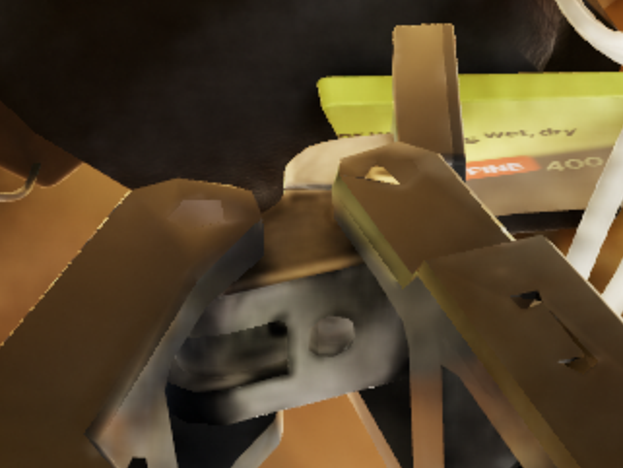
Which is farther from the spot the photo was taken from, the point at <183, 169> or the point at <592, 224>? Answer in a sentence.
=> Given the point at <183, 169> and the point at <592, 224>, the farther one from the lens is the point at <183, 169>.
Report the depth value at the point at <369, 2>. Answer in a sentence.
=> From where the picture was taken, the point at <369, 2> is about 27.7 cm away.
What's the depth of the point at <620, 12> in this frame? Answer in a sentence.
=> From the lens, the point at <620, 12> is about 50.8 cm away.
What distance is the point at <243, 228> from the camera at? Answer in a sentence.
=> From the viewpoint of this photo, the point at <243, 228> is 11.7 cm away.
